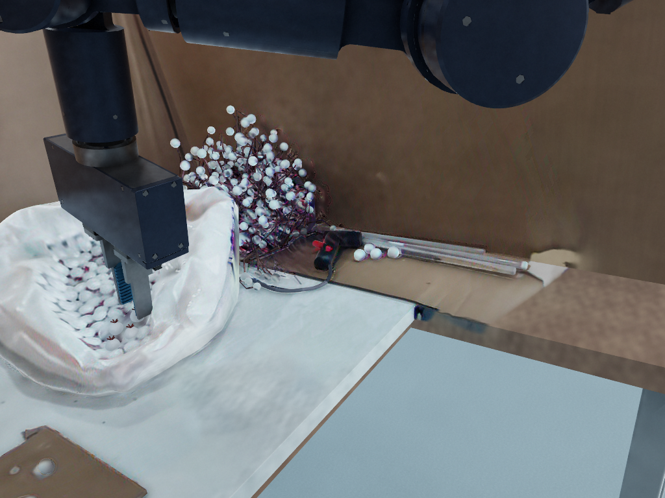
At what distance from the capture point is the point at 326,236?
0.76m

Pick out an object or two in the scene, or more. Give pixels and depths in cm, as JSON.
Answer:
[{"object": "translucent sticks", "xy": [442, 251], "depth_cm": 70.2}]

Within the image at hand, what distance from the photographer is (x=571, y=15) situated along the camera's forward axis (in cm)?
22.6

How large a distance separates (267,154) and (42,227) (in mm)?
335

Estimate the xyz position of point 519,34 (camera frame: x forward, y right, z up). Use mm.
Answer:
(229, 90, 104)

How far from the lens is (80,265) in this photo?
1.946ft

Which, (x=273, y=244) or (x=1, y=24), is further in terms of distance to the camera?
(x=273, y=244)

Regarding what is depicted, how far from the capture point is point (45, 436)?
1.401 ft

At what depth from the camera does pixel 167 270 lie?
562mm

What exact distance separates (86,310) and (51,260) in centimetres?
7.6

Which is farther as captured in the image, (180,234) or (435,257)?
(435,257)

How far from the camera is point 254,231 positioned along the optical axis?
72.2 cm

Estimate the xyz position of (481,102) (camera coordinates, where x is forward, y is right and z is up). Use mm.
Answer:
(244, 77, 75)

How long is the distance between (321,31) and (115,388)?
1.213 feet

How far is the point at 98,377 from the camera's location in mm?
442

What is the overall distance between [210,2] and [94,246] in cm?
43.2

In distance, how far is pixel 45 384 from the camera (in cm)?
44.8

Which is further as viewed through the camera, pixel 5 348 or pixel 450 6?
pixel 5 348
